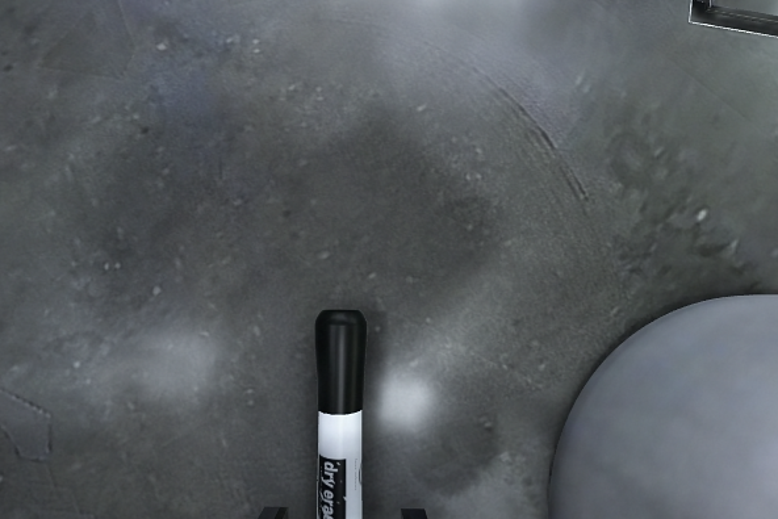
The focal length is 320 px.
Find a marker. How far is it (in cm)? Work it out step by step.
Position in the image: (346, 452)
Edge pixels: (317, 508), (361, 508)
Span in the image = 361 − 317 = 44 px
Real span ≈ 1.5 cm
Distance = focal length × real span / span in the image = 320 × 1.5 / 44 = 10.9 cm
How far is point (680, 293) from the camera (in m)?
0.127
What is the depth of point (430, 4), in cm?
13.7
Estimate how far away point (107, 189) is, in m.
0.128
